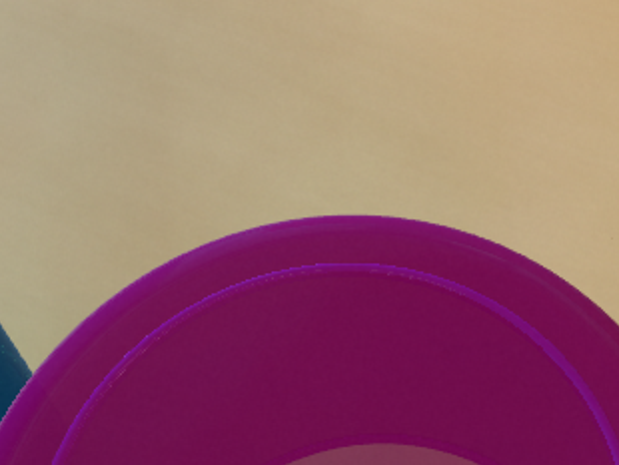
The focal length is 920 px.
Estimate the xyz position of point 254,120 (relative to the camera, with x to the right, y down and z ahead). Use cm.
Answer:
(-2.3, -4.8, 40.5)

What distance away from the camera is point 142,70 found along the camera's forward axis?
43.7 cm

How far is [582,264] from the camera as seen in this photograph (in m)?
0.329

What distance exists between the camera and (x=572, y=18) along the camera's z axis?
401 mm

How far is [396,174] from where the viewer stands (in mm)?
371

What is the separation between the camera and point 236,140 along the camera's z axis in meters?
0.400

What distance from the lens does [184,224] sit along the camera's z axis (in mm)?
379

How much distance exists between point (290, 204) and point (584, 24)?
153 millimetres

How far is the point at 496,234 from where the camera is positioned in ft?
1.130

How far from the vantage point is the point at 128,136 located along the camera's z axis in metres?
0.414

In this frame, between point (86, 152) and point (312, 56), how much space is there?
0.107 m

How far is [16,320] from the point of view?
0.369 m

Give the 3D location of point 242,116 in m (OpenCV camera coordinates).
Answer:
(-0.028, -0.050, 0.407)

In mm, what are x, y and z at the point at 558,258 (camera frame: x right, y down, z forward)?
(91, 10, 332)

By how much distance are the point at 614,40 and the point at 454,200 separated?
0.107m
